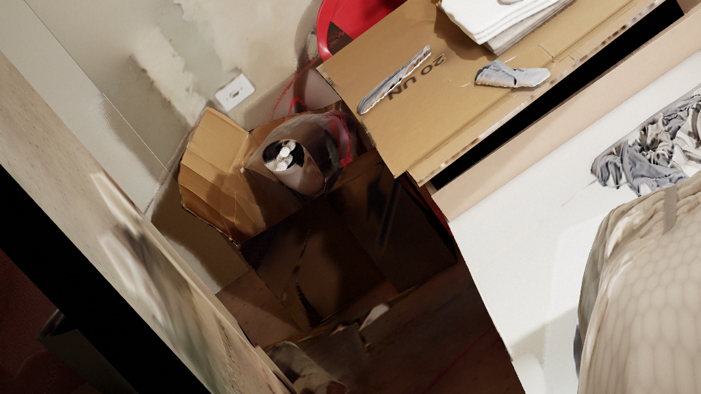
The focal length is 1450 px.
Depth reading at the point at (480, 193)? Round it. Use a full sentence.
The z-distance from the camera to the point at (480, 193) is 10 ft.

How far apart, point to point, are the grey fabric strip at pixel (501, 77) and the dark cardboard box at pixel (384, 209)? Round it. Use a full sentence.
The vector from the grey fabric strip at pixel (501, 77) to the dark cardboard box at pixel (384, 209) has a length of 4 ft.

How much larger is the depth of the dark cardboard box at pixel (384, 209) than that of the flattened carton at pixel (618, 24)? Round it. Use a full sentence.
Relative to the flattened carton at pixel (618, 24), the dark cardboard box at pixel (384, 209) is further back by 4 ft.

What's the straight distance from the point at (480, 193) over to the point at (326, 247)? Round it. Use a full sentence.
The point at (326, 247) lies at a distance from the point at (480, 193) of about 4 ft.

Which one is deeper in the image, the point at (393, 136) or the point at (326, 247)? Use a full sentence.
Of the point at (326, 247) and the point at (393, 136), the one with the larger depth is the point at (326, 247).

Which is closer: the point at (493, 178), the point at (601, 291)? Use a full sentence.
Out of the point at (493, 178) and the point at (601, 291), closest to the camera is the point at (601, 291).

